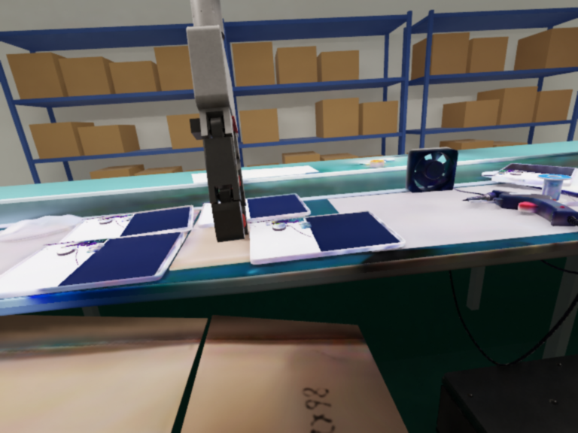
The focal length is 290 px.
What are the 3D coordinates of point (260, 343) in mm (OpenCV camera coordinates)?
(-41, 182, 414)

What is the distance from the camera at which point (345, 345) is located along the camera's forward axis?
419mm

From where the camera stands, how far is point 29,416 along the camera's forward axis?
307mm

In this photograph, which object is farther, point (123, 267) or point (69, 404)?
point (123, 267)

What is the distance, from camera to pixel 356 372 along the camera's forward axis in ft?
1.223

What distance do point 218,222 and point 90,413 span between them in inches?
9.72

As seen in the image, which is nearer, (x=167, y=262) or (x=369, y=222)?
(x=167, y=262)

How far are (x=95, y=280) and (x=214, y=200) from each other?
8.19 inches

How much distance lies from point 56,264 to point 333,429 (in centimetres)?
46.9

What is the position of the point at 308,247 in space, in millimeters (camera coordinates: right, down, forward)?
(31, 50, 465)

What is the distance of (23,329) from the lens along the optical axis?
0.447 m

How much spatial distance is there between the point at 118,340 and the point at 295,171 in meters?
0.954

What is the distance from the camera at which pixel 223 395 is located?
332mm

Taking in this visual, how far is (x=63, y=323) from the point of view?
0.460 metres

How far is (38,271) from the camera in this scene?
0.448m

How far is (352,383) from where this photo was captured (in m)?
0.356

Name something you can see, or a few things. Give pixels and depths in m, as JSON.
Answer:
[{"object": "white rectangular sheet", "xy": [272, 171], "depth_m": 1.299}, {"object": "dark blue soldering gun", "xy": [563, 212], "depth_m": 0.497}, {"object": "blue-white rectangular panel", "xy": [354, 227], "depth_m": 0.528}, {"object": "bag", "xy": [13, 236], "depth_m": 0.616}]

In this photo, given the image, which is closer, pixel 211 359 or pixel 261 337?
pixel 211 359
